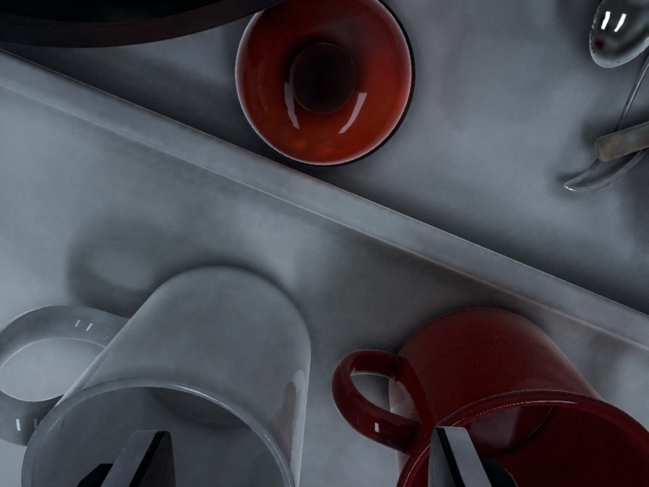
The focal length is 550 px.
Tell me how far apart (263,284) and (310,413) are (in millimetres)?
71

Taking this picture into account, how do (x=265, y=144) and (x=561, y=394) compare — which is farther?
(x=265, y=144)

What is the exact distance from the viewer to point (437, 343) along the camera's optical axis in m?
0.23

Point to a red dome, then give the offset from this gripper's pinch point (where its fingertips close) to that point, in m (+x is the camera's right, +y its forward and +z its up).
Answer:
[315,102], offset (0.002, 0.063, 0.092)

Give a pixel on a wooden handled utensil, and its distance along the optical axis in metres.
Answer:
(625, 143), 0.220 metres

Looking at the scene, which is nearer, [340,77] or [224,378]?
[224,378]

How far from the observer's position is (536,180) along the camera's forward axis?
235mm

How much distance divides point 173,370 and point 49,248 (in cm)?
12.2

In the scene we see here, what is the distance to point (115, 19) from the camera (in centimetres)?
18.3

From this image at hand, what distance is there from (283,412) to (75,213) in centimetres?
13.2

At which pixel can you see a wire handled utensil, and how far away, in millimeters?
(597, 161), 231 millimeters

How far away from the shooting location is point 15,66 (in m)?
0.20

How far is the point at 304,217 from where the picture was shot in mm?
235

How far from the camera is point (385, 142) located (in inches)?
8.93

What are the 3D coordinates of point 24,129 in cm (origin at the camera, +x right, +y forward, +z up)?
(-12.4, 22.8, 4.7)

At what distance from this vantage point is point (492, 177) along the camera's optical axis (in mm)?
235

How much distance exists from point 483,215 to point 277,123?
10.0cm

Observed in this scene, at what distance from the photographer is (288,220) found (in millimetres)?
237

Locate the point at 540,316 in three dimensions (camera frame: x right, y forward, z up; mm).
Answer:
(96, 246, -32)

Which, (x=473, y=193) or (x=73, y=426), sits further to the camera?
(x=473, y=193)
